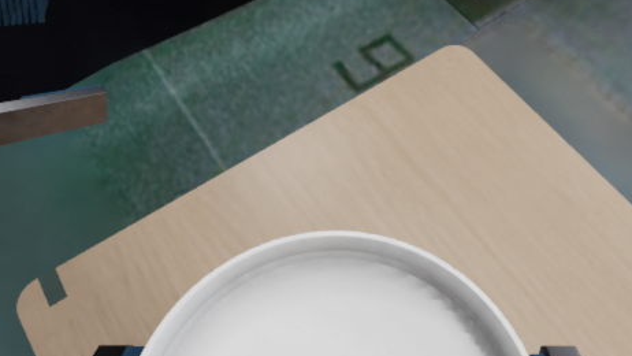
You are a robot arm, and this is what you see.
Pixel [55, 295] sits 566 millimetres from the camera.
Pixel [513, 197] lies at a distance from pixel [55, 295] of about 492 millimetres.
A straight line from pixel [166, 0] to pixel [126, 336] would be 1132 millimetres long.
Taking depth into account, pixel [510, 206] and pixel [194, 296] are 559 millimetres apart.
From where the picture was taken, pixel [513, 197] is about 593 millimetres away.
Comparing how far pixel [166, 0] and pixel [194, 296] are from the camera, the nearer is pixel [194, 296].
Comparing how far pixel [404, 259] and pixel [510, 206] are from the camera, the farther is pixel [510, 206].
